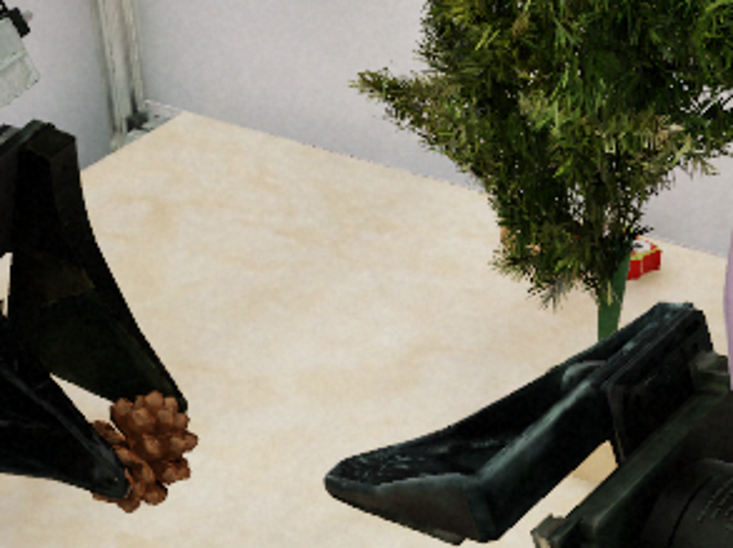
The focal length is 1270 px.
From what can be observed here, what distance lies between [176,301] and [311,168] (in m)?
0.218

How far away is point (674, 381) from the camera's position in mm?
377

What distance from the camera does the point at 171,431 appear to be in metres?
0.505

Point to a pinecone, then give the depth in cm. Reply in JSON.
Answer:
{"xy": [151, 469], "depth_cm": 49.5}

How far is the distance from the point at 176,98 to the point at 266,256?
0.939ft

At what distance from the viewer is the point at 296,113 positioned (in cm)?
111.2

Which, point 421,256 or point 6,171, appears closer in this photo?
point 6,171

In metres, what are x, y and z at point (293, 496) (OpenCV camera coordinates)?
(-0.041, 0.127, 0.728)

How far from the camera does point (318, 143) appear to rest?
111.4 centimetres

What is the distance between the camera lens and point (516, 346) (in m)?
0.849

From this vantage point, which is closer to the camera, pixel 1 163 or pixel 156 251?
pixel 1 163

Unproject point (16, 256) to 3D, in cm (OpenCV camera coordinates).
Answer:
(-13.4, -0.6, 50.3)

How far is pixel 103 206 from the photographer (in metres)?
1.021

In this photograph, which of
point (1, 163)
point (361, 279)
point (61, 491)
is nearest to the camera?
point (1, 163)

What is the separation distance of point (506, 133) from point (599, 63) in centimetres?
6.8

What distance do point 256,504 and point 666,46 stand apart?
0.348 m

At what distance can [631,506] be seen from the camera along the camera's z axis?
344 millimetres

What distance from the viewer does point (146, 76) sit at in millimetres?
1187
